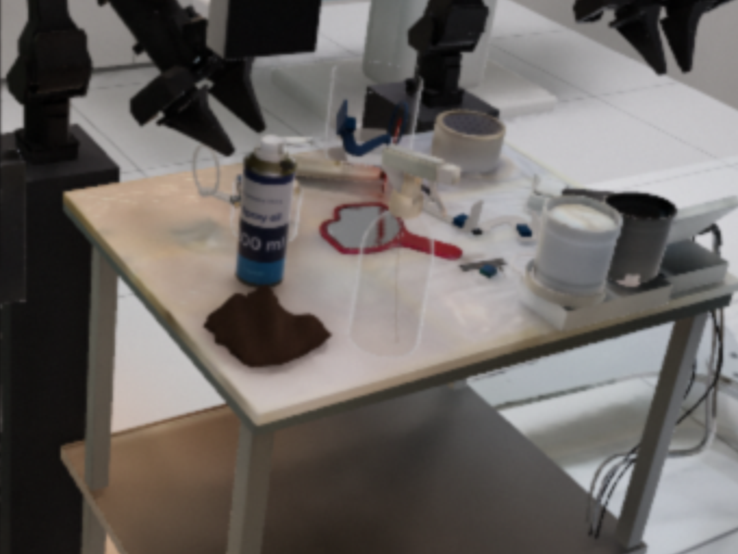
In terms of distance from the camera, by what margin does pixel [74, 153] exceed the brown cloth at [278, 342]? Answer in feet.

approximately 1.1 ft

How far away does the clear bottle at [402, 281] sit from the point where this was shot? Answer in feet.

approximately 3.8 ft

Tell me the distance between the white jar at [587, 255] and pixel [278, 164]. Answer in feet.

approximately 1.1 ft

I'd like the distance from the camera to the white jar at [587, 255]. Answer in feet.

approximately 4.1 ft

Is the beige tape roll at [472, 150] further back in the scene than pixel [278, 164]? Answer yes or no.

yes

